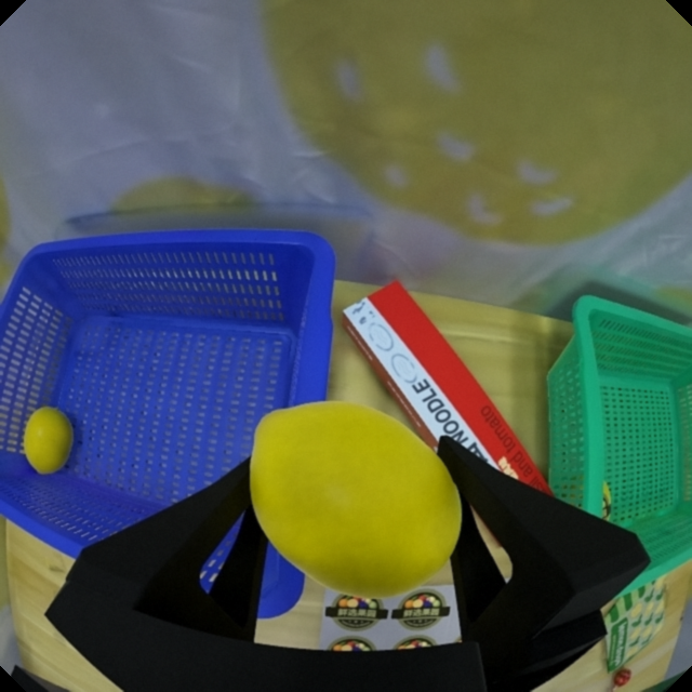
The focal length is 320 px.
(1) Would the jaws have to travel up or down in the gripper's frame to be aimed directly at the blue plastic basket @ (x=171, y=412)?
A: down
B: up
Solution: A
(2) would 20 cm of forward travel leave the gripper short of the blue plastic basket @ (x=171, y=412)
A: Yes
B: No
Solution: B
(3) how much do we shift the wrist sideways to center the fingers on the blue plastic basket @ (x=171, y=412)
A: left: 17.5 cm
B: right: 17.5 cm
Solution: A
